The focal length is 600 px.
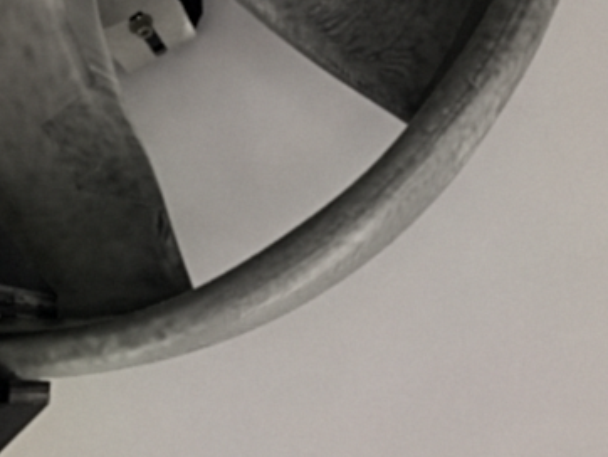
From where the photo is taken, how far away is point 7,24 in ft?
0.505

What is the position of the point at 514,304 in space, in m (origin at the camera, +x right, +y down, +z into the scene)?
(0.080, 0.030, 0.233)

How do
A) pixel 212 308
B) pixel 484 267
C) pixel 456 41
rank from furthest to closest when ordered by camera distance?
pixel 484 267 → pixel 456 41 → pixel 212 308

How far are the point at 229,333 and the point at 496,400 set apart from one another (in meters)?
0.133

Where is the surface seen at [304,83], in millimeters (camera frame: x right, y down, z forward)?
(0, -59, 254)

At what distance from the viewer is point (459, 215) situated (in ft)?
0.788

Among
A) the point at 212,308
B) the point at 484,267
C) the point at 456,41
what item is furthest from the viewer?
the point at 484,267

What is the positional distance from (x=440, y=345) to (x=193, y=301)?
5.10 inches

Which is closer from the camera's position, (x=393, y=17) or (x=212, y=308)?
(x=212, y=308)

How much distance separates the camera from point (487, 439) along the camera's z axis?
0.741 feet

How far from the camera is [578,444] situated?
223 millimetres

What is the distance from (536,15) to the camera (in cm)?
13.8

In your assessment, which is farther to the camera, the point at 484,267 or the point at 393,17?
the point at 484,267

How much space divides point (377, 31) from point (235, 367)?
13.7cm

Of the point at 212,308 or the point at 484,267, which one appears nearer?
the point at 212,308

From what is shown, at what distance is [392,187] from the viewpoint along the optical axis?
133 millimetres

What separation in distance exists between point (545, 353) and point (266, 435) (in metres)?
0.111

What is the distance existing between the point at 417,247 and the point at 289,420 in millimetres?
85

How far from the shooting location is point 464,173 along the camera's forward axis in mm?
243

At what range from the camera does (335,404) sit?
23.2 cm

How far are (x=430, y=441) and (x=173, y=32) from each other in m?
0.192

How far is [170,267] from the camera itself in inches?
6.54

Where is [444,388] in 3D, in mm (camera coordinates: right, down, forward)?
(54, 62, 230)
